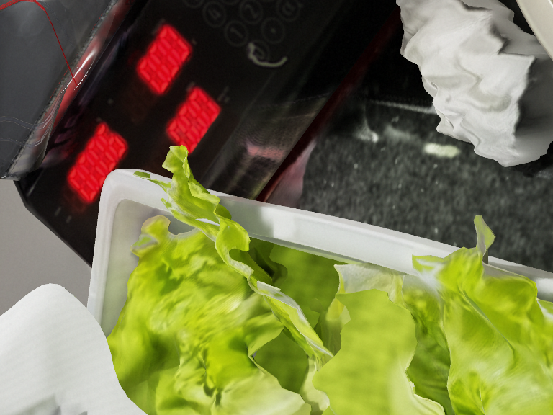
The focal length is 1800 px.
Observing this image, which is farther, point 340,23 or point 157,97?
point 157,97

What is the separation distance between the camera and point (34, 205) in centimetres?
115.3

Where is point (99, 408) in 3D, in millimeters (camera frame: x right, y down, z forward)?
(-93, 105, 942)

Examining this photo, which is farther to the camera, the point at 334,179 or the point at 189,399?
the point at 334,179

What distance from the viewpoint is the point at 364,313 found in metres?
0.822

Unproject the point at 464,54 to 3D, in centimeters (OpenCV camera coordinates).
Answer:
(9.6, -7.9, 92.2)

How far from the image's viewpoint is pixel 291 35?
1.032 m

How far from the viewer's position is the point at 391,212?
102.6cm

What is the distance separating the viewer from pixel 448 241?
3.253 ft

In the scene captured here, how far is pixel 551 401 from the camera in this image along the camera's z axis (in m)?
0.726

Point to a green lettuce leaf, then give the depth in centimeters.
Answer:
(363,350), 82.5 centimeters

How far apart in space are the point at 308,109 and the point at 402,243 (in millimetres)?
261

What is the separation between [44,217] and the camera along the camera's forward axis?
1153 millimetres

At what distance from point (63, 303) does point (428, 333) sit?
8.28 inches

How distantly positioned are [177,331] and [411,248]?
0.191m

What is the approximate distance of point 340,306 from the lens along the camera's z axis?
878 mm

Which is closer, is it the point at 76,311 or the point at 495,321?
the point at 495,321

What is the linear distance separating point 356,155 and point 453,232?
0.296 ft
